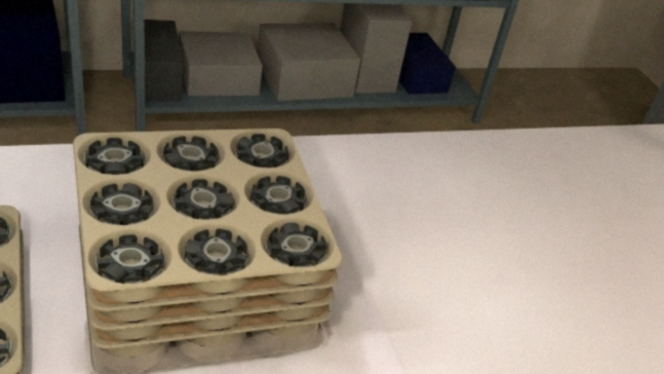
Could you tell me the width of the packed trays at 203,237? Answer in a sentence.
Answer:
The packed trays at 203,237 is approximately 34.0cm in width.
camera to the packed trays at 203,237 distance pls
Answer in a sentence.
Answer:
The packed trays at 203,237 is at a depth of 109.0cm.
